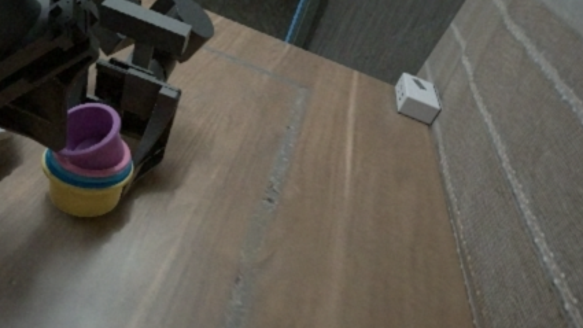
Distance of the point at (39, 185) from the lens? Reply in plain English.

About 419 millimeters from the camera.

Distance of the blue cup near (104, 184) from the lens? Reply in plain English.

About 387 millimeters from the camera.

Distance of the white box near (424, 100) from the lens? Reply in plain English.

About 924 millimeters from the camera.

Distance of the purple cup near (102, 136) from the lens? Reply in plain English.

About 425 millimeters from the camera.

